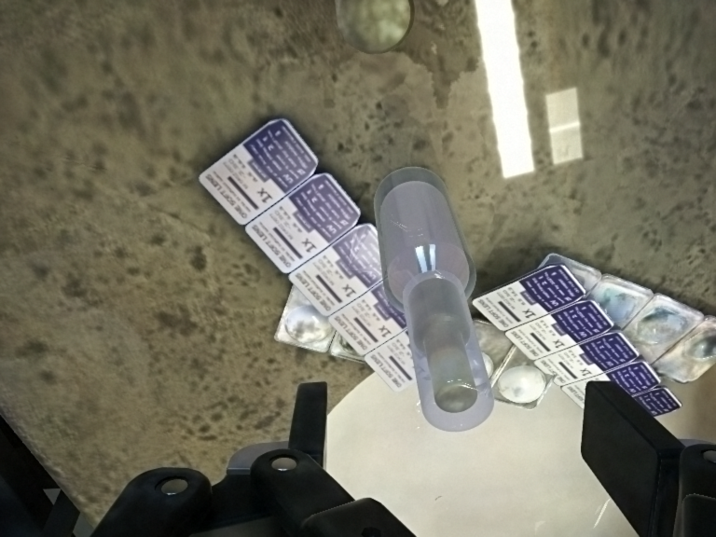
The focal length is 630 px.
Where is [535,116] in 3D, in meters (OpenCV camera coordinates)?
(0.074, -0.064, 0.265)

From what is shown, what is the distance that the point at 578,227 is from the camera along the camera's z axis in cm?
29.3

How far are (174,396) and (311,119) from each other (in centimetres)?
17.3

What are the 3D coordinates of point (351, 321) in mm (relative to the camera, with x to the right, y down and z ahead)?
(-3, 25, 302)

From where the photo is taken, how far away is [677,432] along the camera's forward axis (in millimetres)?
567

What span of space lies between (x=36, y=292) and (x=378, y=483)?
0.344 m

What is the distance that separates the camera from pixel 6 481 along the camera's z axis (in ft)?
1.259

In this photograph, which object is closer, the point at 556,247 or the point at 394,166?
the point at 394,166

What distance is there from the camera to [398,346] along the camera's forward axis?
31.1 centimetres

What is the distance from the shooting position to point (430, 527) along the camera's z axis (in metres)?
0.583

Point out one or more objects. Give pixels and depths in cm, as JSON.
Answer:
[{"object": "white purple blister packs", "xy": [578, 353], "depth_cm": 31.8}, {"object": "small clear bottle", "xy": [422, 213], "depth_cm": 23.6}]

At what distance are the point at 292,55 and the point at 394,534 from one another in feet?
0.669

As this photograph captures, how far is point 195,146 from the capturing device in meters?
0.268

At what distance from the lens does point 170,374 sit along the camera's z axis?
33.4 cm

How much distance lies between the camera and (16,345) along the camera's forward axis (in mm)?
321

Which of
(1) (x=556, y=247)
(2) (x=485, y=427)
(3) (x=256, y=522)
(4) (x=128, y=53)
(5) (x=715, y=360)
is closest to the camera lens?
(3) (x=256, y=522)

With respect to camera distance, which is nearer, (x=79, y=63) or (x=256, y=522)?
(x=256, y=522)

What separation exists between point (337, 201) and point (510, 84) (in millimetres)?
87
